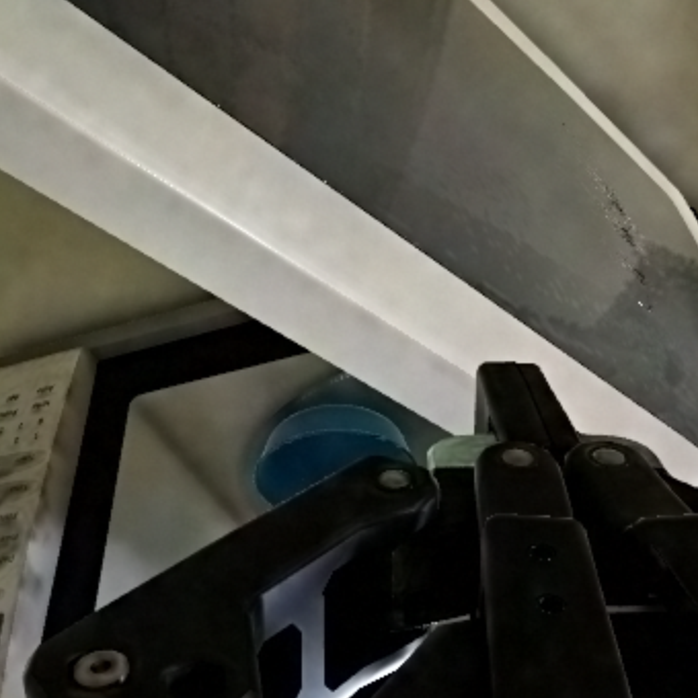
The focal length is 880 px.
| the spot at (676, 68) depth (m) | 0.511 |
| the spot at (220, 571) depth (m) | 0.099 |
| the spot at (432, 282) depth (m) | 0.243 |
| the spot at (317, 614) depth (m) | 0.106 |
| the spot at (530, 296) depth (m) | 0.279 |
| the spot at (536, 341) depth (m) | 0.270 |
